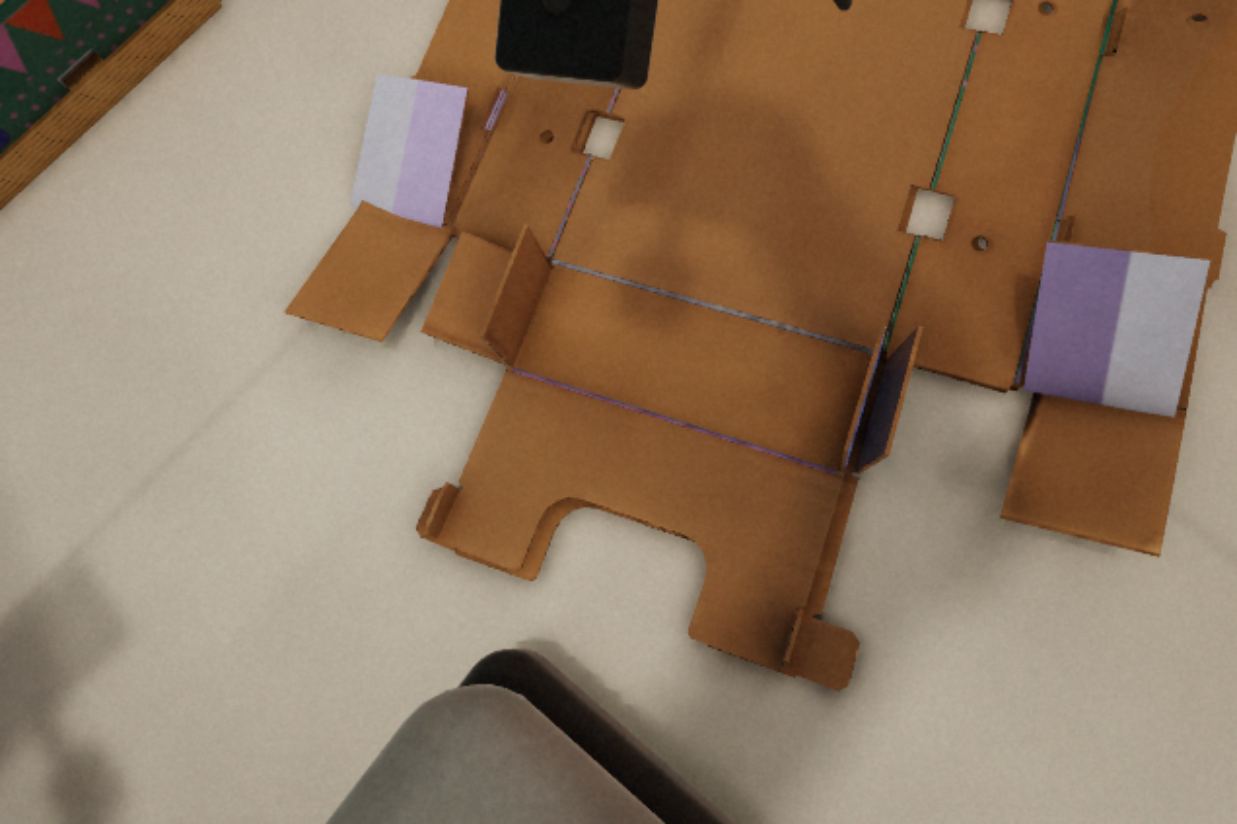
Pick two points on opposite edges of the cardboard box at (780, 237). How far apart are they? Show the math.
Actual size ≈ 49.1 cm
Endpoints: (476, 174), (1196, 325)
Size in the image = √((1196 - 476)² + (325 - 174)²) = 736 px
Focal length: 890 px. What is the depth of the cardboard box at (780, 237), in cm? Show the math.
Distance from the camera = focal length × actual size / size in the image = 890 × 49.1 / 736 = 59.4 cm
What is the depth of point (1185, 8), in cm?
62.6
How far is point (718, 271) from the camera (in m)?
0.633
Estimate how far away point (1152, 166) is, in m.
0.595
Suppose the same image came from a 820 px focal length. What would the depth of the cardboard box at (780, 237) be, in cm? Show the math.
Distance from the camera = focal length × actual size / size in the image = 820 × 49.1 / 736 = 54.7 cm
